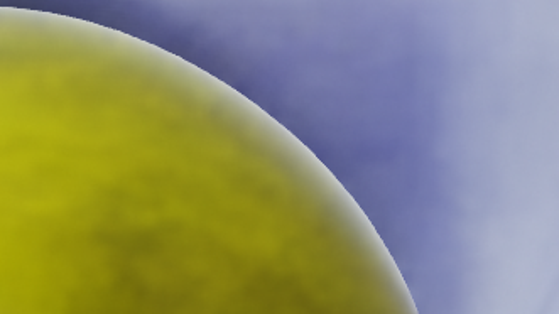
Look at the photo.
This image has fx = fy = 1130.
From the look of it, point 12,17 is 8 cm from the camera.
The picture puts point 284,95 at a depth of 12 cm.
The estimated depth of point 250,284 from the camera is 7 cm.
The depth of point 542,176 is 14 cm.
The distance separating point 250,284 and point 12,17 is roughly 3 cm.
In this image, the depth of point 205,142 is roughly 8 cm.
